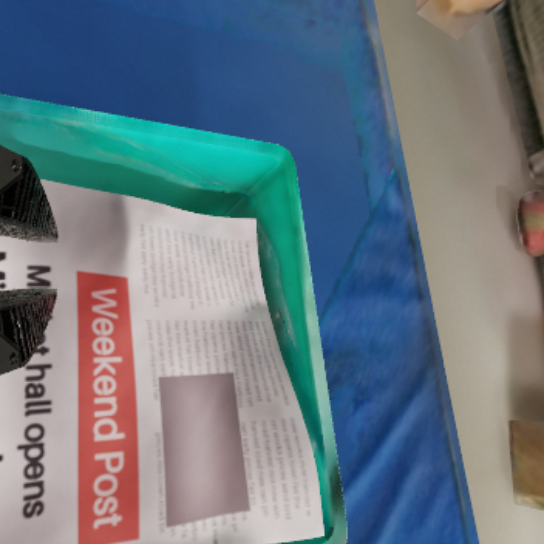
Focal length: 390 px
The distance from the camera to the point at (x=183, y=152) comes out to 29 centimeters.
The estimated distance from the point at (x=263, y=419) to the point at (x=23, y=408) is 15 centimeters.
The scene depth at the point at (x=85, y=431) is 20 centimeters.
A string stretched from the point at (x=288, y=204) to the point at (x=85, y=431) would measure 22 centimeters.
The point at (x=76, y=285) lies at a distance from the point at (x=263, y=393) of about 15 centimeters.
In this image, the depth of the point at (x=288, y=204) is roughly 32 centimeters.
